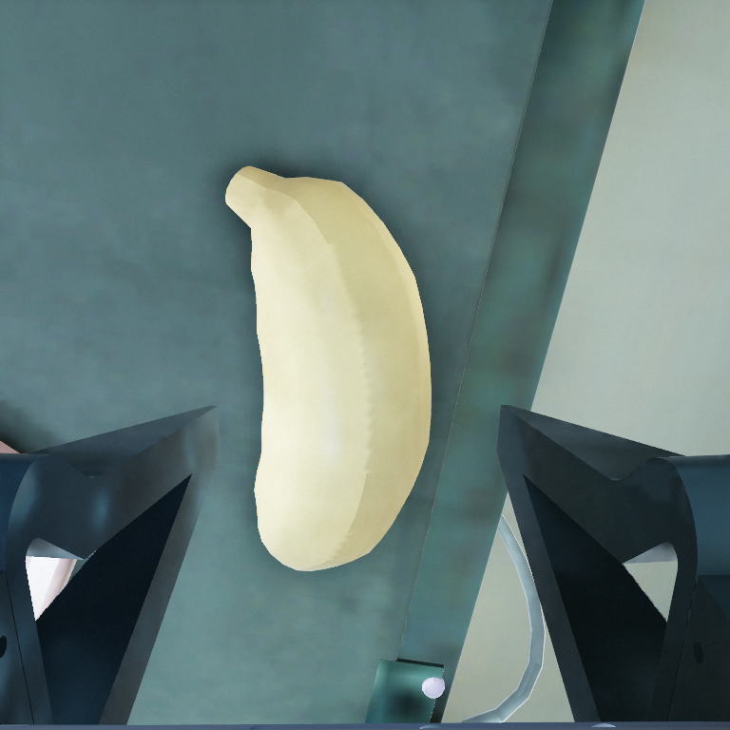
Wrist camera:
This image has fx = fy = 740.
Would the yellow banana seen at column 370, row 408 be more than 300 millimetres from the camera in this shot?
No.
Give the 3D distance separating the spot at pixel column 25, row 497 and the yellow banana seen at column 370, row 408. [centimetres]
7.7 centimetres.
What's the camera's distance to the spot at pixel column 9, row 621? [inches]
3.0 inches.
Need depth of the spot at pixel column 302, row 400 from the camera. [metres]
0.147 metres.
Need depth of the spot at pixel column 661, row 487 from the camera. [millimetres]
82 millimetres.
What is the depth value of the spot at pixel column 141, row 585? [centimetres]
11.4 centimetres.
